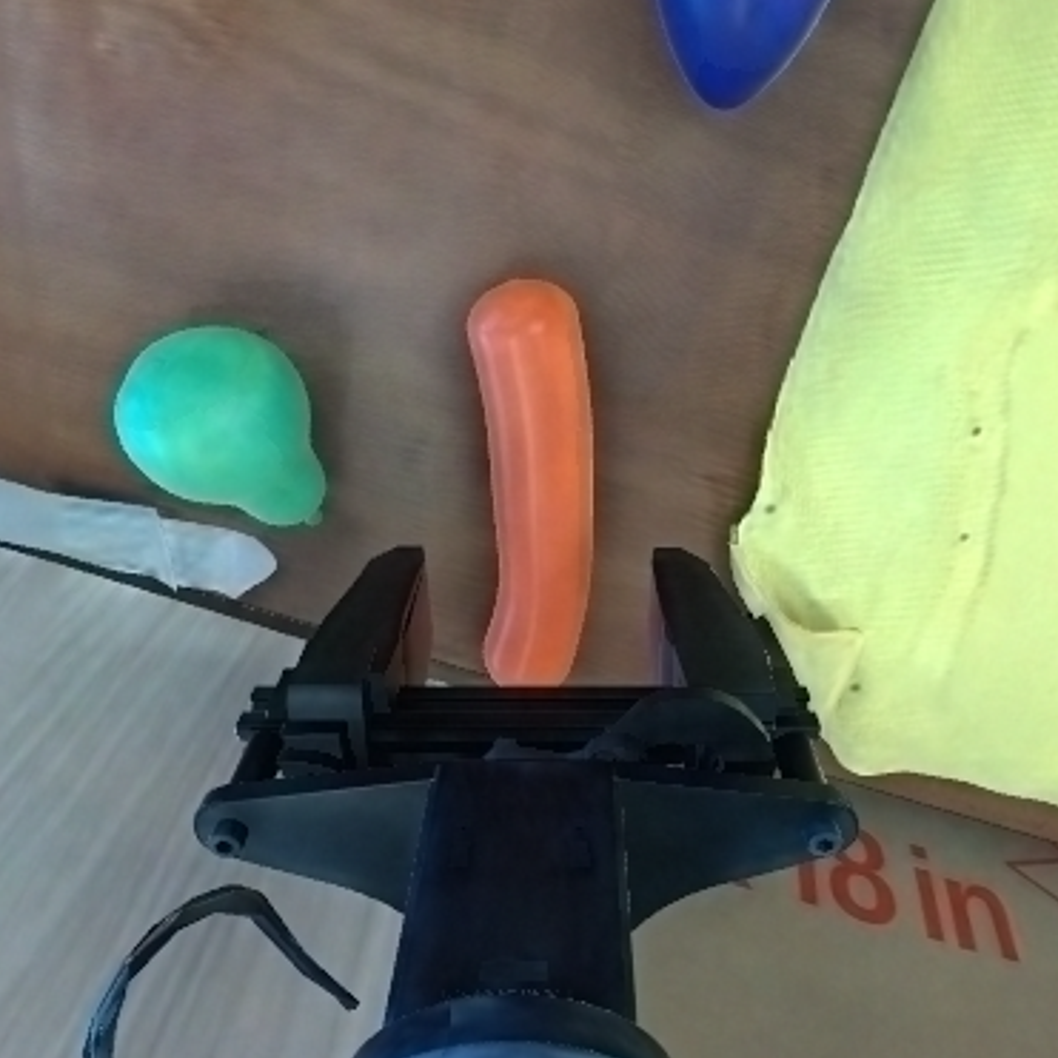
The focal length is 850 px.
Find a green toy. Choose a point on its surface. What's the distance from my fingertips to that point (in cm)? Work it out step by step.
Where the fingertips would meet: at (539, 589), depth: about 18.7 cm
Green toy: at (186, 392), depth: about 17.5 cm
Forward = object depth - fingertip depth = 17.5 - 18.7 = -1.2 cm
Right of the fingertips: about -7.3 cm
Down from the fingertips: about -4.2 cm
Distance = sqrt(forward^2 + right^2 + down^2) = sqrt((-1.2)^2 + (-7.3)^2 + (-4.2)^2) = 8.5 cm
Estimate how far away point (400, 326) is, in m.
0.206
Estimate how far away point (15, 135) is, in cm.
18.7
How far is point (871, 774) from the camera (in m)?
0.266
